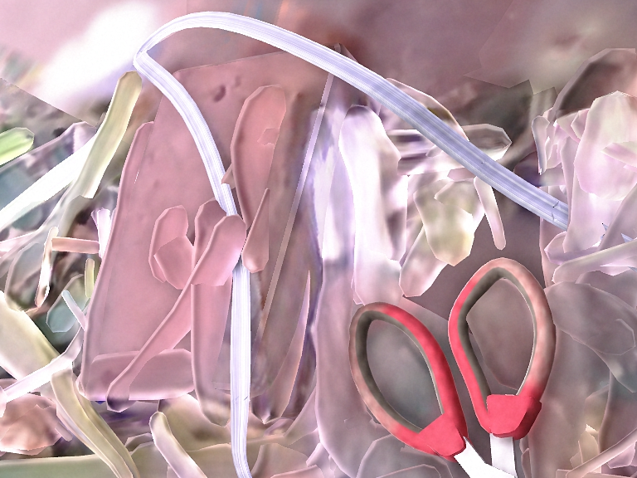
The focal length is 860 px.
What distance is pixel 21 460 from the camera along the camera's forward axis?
424 millimetres

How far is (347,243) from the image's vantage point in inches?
16.95

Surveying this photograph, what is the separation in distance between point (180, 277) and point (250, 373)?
7.2cm

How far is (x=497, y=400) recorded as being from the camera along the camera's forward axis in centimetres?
35.9

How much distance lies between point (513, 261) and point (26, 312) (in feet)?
0.986

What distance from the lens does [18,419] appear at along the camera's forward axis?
1.429ft

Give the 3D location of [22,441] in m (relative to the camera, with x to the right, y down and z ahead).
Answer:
(-0.148, 0.102, 0.429)

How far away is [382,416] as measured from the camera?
387mm

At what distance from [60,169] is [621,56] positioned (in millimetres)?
362

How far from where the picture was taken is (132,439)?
1.389 feet

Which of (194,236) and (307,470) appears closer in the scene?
(307,470)

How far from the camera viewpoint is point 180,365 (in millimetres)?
408

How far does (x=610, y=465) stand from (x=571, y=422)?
0.023 m

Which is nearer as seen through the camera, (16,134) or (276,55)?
(276,55)

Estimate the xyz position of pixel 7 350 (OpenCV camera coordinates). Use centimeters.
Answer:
(-18.3, 6.6, 50.4)

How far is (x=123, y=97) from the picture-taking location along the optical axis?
0.518 m

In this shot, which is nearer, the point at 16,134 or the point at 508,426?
the point at 508,426
